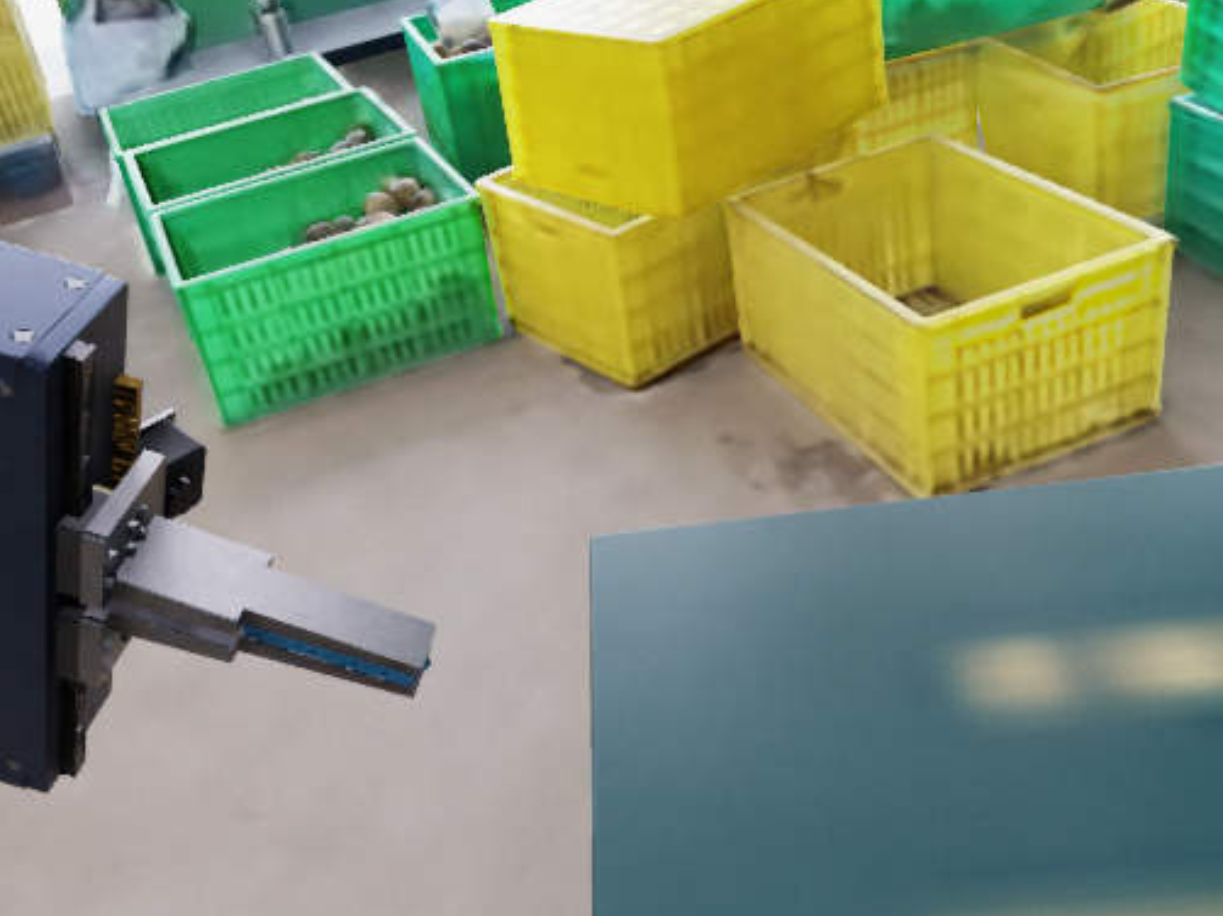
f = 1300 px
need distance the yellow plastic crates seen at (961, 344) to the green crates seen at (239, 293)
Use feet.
It comes to 3.4 ft.
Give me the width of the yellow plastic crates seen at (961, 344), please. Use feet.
1.9 ft
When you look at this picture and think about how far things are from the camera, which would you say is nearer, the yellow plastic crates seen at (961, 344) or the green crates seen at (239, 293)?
Looks like the yellow plastic crates.
